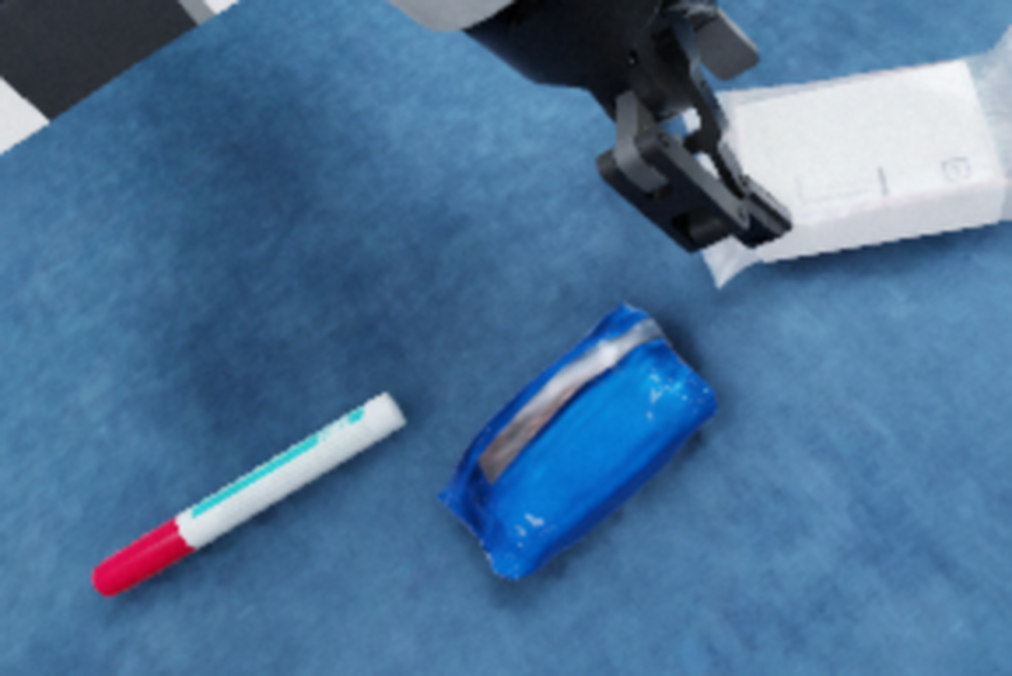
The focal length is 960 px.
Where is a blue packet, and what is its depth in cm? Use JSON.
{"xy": [600, 464], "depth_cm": 37.4}
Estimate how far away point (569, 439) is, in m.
0.379
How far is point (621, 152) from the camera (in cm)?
32.0
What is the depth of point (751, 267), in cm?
43.1
